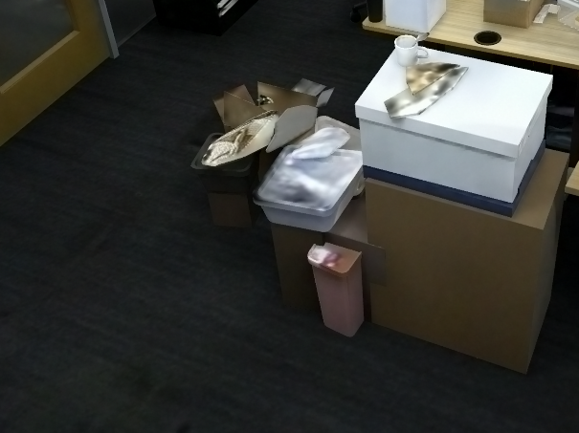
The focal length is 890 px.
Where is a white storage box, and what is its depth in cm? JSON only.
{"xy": [458, 180], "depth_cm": 264.6}
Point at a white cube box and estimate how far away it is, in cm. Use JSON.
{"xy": [413, 12], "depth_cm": 310.4}
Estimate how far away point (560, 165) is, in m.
2.781
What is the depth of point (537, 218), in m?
2.614
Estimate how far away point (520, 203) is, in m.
2.671
